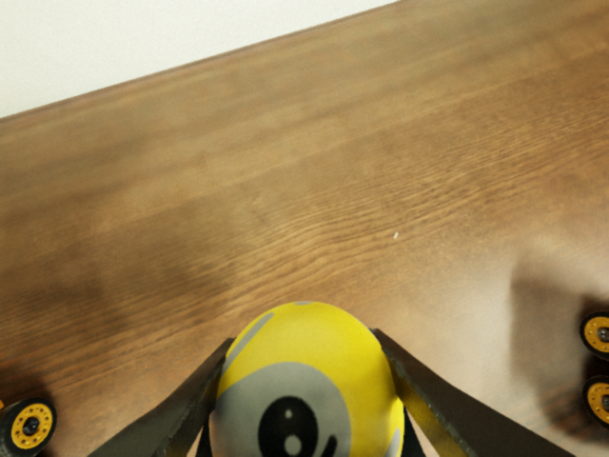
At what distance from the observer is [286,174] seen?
0.693 feet

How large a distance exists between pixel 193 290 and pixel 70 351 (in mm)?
92

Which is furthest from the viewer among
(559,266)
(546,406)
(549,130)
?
(549,130)

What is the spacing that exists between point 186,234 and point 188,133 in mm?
96

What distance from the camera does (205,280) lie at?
0.186m

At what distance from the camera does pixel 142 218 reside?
19.8 cm

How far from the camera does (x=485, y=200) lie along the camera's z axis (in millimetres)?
207

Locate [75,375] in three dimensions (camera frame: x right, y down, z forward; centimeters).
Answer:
(-15.9, 10.2, 16.7)

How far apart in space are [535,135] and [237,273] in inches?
11.77

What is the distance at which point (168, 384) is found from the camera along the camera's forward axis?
166 mm

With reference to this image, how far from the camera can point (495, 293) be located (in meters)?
0.186

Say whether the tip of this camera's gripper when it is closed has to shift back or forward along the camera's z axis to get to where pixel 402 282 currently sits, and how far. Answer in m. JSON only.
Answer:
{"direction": "forward", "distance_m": 0.095}

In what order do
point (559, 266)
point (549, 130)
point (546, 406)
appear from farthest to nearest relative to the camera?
point (549, 130)
point (559, 266)
point (546, 406)

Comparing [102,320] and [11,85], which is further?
[11,85]

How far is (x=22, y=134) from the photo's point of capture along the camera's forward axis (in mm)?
218

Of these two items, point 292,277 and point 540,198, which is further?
point 540,198

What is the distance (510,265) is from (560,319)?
0.050 meters

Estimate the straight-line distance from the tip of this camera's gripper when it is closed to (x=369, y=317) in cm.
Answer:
10.3

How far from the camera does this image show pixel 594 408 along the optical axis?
15.8 cm

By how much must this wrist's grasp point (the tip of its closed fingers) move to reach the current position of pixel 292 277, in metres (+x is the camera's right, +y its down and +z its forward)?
(-0.009, -0.008, 0.095)

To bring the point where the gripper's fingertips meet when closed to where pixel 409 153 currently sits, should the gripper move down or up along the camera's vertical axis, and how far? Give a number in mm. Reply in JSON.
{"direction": "up", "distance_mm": 114}

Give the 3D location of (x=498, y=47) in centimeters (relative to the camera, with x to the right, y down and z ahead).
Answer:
(20.6, -19.3, 25.6)

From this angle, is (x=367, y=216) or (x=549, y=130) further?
(x=549, y=130)

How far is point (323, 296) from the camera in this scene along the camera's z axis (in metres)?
0.184

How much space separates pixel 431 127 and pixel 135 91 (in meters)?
0.287

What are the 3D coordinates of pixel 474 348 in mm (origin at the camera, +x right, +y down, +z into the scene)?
(124, 88, 175)

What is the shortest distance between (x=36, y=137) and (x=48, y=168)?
1.42 inches
